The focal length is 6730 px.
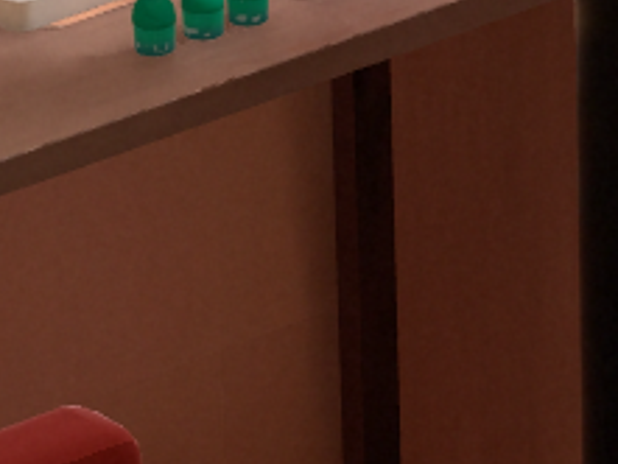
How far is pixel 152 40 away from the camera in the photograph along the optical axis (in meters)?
3.872

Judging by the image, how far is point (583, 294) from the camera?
360.7 cm

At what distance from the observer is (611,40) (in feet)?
11.514

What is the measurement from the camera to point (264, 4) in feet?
12.835

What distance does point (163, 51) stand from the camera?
3.877m
